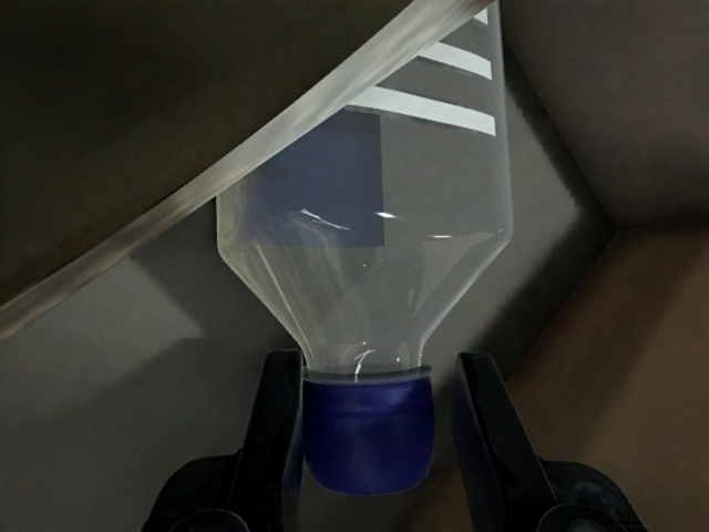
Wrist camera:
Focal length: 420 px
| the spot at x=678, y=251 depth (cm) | 17 |
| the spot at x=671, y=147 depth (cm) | 16 |
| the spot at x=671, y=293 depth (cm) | 15 |
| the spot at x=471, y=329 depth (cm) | 16 |
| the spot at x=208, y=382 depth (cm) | 12 |
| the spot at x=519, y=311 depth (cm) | 17 |
